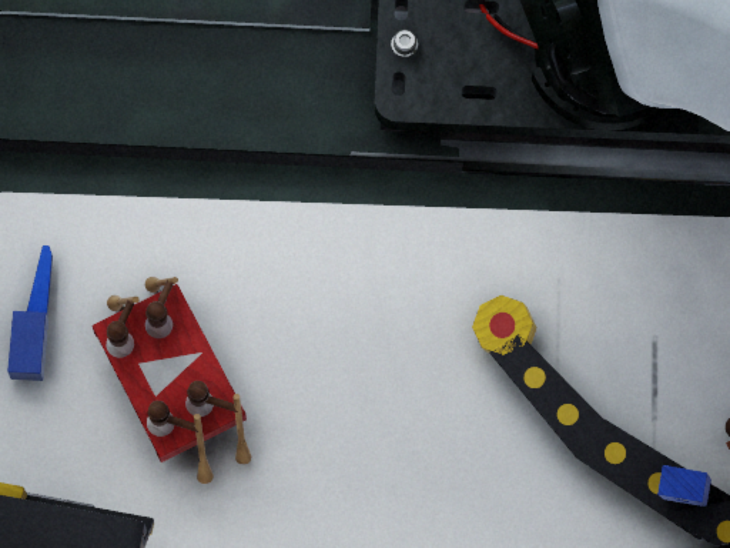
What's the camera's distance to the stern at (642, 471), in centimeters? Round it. 105 centimetres.
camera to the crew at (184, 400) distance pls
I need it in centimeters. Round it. 105 centimetres.
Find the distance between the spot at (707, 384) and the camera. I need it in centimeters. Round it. 108 centimetres.
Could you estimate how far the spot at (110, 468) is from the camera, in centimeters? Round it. 106 centimetres.
